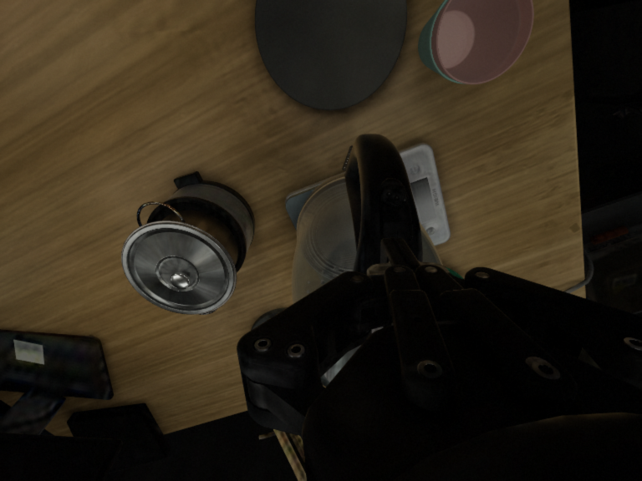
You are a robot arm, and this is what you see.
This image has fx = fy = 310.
> Which is further off, the silver cookware located at (197, 267) or the point at (293, 231)?
Options: the silver cookware located at (197, 267) | the point at (293, 231)
the point at (293, 231)
> depth check: the silver pot located at (224, 235) beyond the point at (203, 398)?
Options: Yes | No
No
> Please tell me whether the teal cup located at (424, 35) or the point at (480, 118) is farther from the camera.
Options: the point at (480, 118) | the teal cup located at (424, 35)
the point at (480, 118)
